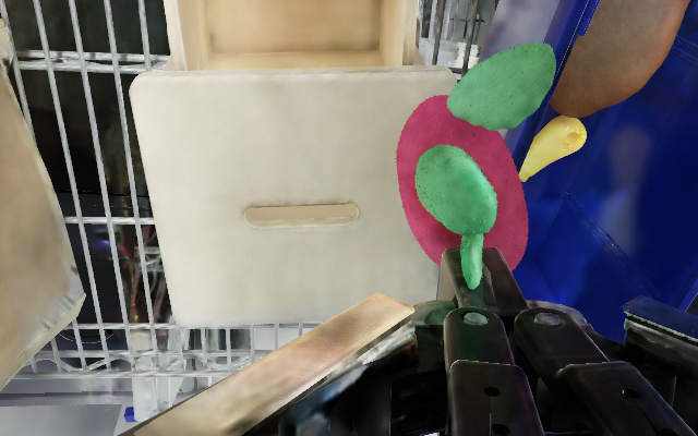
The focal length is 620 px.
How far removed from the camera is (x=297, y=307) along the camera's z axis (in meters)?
0.36

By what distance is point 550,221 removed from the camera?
466 mm

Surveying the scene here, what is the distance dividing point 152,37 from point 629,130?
542mm

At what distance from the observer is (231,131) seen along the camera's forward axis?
29.5cm

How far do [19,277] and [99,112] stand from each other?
406 millimetres

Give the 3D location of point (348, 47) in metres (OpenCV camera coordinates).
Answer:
(0.000, -0.104, 0.380)

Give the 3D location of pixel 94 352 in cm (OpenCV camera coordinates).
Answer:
(-22.3, 11.8, 54.3)

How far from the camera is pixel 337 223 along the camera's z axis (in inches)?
12.95

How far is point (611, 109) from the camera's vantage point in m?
0.41

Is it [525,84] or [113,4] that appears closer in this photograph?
[525,84]

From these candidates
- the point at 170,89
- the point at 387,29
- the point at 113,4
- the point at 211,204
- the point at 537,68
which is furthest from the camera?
the point at 113,4

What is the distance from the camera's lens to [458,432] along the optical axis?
0.09m

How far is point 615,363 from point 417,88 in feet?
0.68

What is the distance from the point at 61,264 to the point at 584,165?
379mm

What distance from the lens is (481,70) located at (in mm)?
174

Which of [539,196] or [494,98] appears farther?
[539,196]

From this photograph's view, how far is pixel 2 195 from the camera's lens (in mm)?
384
